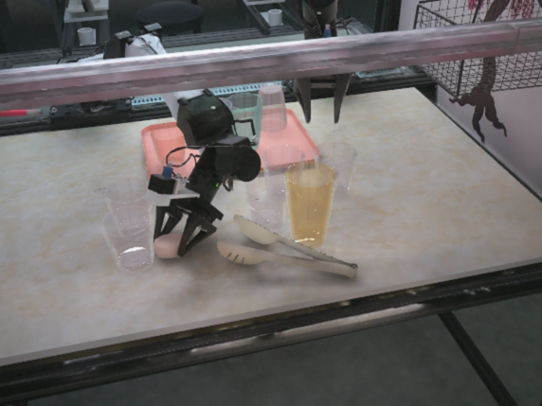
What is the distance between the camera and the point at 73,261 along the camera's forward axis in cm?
95.1

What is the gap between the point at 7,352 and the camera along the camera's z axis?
79.3 cm

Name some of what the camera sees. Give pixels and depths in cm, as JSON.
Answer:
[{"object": "yellow glass", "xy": [308, 178], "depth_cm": 95.8}, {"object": "clear glass", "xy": [345, 164], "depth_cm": 103.3}]

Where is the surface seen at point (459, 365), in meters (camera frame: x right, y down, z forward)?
(0.572, 0.496, 1.680)

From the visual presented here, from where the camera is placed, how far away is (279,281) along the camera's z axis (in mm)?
904

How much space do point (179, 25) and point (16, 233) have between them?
5.451 ft

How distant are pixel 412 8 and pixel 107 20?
1.053 metres

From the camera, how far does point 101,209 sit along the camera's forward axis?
42.26 inches

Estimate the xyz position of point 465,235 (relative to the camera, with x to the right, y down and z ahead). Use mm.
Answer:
(350, 58, 994)

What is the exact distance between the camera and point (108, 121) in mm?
1375

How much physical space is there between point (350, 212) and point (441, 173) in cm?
24.4

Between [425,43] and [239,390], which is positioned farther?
[239,390]

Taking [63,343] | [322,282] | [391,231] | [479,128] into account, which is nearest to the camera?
[63,343]

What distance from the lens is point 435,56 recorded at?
625 mm

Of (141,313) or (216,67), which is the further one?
(141,313)

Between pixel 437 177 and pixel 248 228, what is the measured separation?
0.432m

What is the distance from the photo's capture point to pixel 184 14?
2.469 metres

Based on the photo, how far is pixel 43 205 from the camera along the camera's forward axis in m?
1.086
